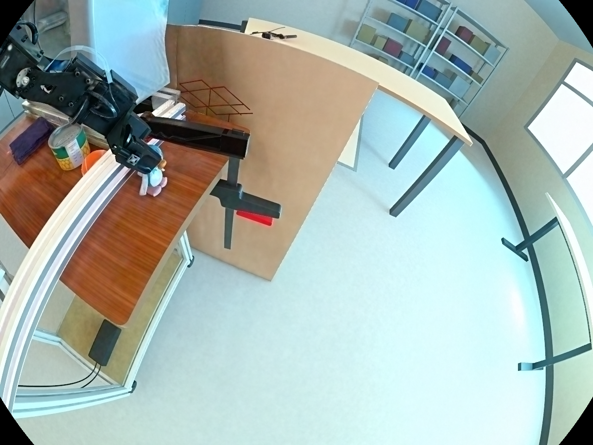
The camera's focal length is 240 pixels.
Estimate how far from the lens the spot at pixel <266, 168> is.
About 518 millimetres.
How far is the can at <66, 153> away from the dark purple cloth at <44, 129>?
About 177 millimetres.
closest to cam between the dark purple cloth at <44, 129> and the spot at pixel <64, 276>?
The spot at pixel <64, 276>.
Work out whether the spot at pixel <110, 236> or the spot at pixel <148, 323> is the more distant one.
The spot at pixel <148, 323>.
Can you tell how far the can at <66, 153> is from the camera?
About 226 millimetres.
Tell me whether the spot at pixel <135, 59> is closer to the camera than the spot at pixel <285, 113>.
Yes.
Does the spot at pixel <254, 167> lie beyond 1000 millimetres of the camera?
No.
